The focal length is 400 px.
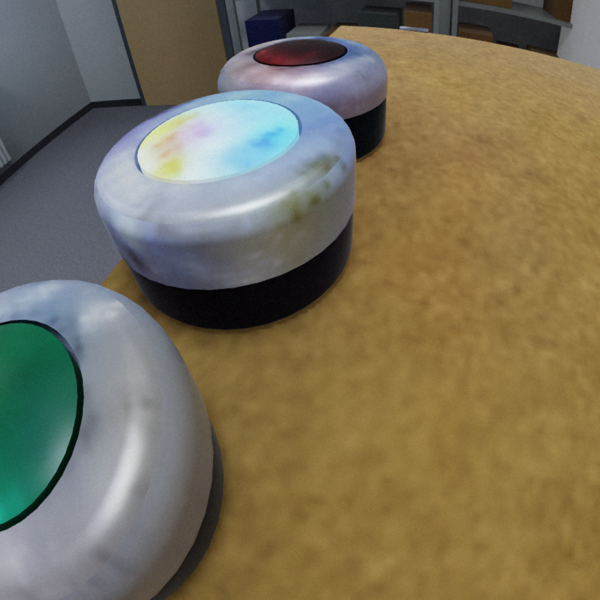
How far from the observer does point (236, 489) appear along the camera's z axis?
8.0cm

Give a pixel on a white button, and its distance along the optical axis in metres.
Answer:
(239, 246), 0.082 metres

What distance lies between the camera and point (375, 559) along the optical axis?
69mm

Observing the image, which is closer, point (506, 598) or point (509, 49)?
point (506, 598)

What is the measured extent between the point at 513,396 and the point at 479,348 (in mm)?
16

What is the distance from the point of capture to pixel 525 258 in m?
0.118

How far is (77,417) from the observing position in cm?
5.2

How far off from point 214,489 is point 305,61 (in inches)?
5.56

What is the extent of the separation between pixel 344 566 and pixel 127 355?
0.059 meters

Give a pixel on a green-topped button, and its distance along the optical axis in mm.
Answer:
(138, 506), 46 mm

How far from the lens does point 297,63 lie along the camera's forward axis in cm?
13.2

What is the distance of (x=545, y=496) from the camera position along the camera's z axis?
0.073 m

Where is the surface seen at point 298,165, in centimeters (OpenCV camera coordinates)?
(0.0, -2.9, 8.5)

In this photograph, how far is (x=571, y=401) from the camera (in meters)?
0.087

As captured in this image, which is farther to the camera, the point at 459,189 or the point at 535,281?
the point at 459,189

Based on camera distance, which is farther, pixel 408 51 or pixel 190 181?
pixel 408 51

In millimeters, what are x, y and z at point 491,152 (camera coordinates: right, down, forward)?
(87, -64, 158)

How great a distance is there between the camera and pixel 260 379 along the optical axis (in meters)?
0.097

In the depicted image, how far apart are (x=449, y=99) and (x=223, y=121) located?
0.156 metres
